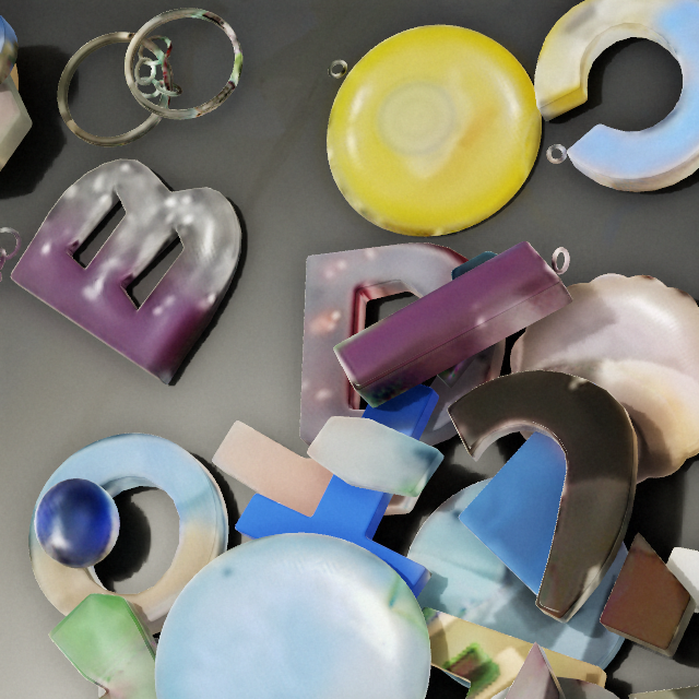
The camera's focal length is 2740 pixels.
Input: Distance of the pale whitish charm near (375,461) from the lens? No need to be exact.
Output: roughly 57cm
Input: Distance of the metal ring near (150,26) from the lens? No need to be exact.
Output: roughly 63cm
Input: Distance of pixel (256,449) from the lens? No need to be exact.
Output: roughly 59cm
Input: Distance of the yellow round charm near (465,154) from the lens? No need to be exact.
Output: roughly 60cm
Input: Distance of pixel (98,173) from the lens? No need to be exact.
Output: roughly 62cm
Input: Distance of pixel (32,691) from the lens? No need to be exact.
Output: roughly 59cm
